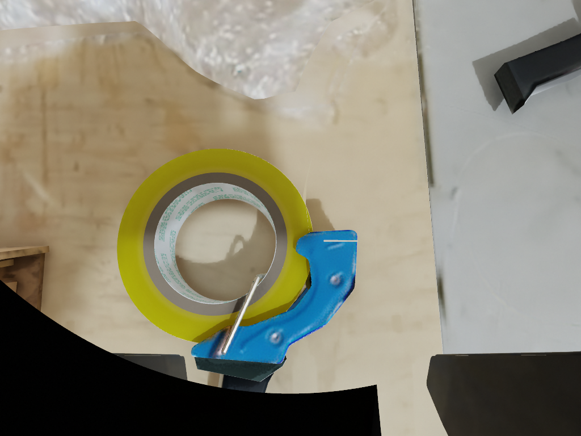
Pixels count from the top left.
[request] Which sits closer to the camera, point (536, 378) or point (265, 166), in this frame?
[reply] Point (536, 378).
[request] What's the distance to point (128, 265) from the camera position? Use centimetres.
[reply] 23.8 cm.
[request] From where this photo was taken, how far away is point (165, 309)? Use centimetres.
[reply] 23.4 cm.
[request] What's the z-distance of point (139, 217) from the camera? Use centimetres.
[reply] 24.4 cm.
